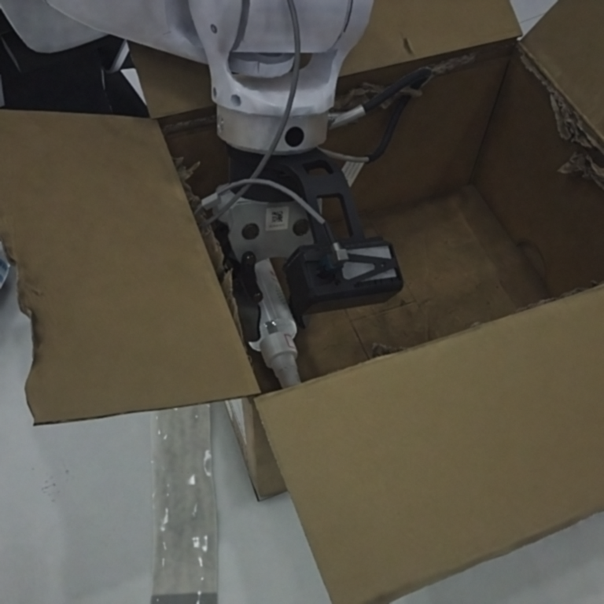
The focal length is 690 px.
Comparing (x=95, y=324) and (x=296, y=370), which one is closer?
(x=95, y=324)

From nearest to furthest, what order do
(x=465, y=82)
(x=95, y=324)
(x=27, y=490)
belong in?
(x=95, y=324) → (x=27, y=490) → (x=465, y=82)

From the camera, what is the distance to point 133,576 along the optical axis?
18.62 inches

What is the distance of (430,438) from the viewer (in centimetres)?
35.5

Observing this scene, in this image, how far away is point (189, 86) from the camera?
1.618 feet

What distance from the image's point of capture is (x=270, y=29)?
410mm

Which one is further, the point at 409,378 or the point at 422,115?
the point at 422,115

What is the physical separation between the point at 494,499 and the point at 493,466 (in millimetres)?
17

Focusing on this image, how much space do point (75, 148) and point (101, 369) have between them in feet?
0.55

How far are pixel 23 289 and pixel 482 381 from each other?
0.810 feet

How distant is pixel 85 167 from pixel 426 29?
284 millimetres

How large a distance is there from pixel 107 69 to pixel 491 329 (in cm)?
98.6

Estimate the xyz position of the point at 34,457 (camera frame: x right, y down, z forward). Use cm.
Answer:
(-20.1, 11.6, 51.8)

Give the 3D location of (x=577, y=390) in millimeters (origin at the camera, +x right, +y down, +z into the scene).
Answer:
(148, 48, 372)

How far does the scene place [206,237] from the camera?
1.479ft

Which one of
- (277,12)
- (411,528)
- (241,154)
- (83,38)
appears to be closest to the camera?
(411,528)

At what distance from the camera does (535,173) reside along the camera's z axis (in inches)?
22.59

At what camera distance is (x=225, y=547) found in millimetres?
485

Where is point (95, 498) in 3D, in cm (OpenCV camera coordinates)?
(-15.0, 14.2, 50.2)

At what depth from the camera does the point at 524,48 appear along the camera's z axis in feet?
1.80

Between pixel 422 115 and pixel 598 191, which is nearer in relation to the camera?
pixel 598 191

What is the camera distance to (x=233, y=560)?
0.48m

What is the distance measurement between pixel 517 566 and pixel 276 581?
169 millimetres
